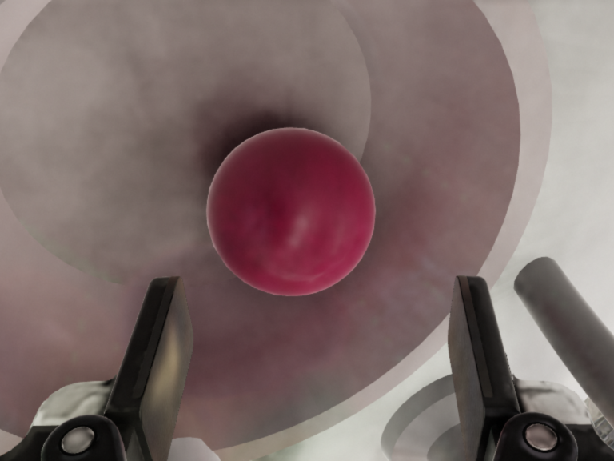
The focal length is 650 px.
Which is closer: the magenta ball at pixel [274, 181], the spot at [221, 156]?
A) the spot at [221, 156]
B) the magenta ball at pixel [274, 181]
B
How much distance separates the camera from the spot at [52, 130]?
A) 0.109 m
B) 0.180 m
B
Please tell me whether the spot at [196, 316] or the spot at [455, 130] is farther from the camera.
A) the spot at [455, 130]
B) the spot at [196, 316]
B
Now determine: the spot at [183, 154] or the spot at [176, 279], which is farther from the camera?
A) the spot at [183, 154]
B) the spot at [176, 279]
A
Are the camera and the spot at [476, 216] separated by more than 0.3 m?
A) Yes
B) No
B
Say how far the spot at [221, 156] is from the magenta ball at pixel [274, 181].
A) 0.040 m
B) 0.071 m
A
